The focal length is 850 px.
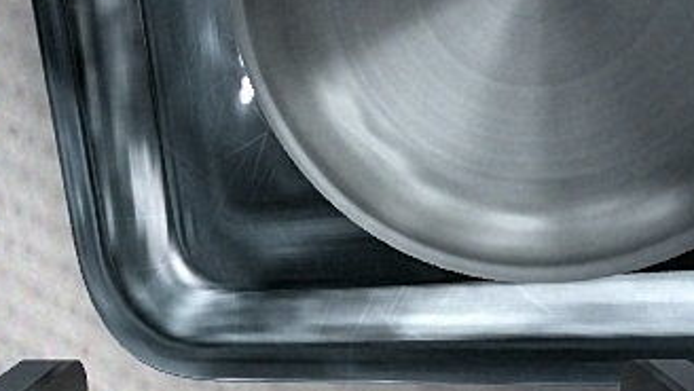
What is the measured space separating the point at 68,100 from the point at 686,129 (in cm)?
15.7

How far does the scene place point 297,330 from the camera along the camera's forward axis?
8.63 inches

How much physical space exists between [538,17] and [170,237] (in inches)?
4.64

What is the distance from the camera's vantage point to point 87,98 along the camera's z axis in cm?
23.3

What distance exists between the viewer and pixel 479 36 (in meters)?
0.20

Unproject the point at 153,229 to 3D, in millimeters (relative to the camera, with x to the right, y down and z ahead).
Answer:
(-55, 10, 243)

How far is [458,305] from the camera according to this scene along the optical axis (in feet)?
0.68

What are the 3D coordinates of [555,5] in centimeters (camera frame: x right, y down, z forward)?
(4.6, -4.1, 19.2)

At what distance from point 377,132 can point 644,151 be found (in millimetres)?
62

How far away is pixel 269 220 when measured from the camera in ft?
0.76

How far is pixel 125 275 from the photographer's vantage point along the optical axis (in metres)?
0.24

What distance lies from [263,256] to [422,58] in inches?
2.76

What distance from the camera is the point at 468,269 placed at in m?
0.19

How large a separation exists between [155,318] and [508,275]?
102 millimetres

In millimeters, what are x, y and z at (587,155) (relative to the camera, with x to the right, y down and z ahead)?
(54, -9, 193)

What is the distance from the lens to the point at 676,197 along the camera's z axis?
0.595 feet

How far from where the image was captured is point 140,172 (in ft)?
0.79
